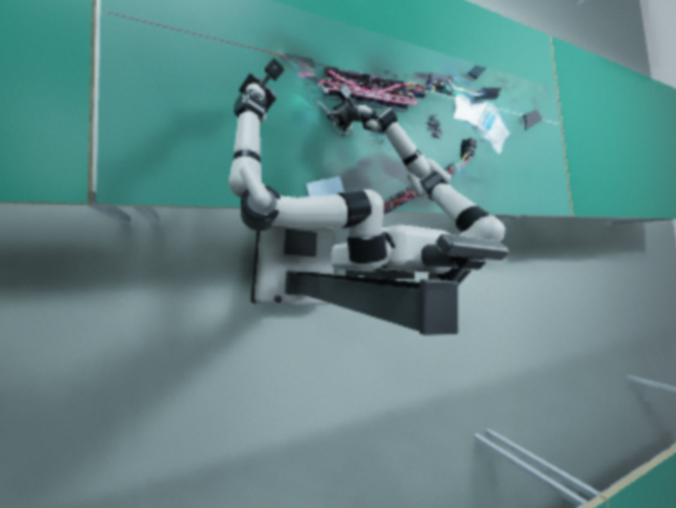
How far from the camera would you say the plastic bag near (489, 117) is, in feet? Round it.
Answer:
5 feet.
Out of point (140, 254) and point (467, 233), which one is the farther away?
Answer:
Point (140, 254).
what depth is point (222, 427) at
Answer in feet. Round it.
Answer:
5 feet.
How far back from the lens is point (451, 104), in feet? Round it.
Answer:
5 feet.
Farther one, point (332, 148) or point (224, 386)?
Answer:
Point (224, 386).
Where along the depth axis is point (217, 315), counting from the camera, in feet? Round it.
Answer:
5 feet.
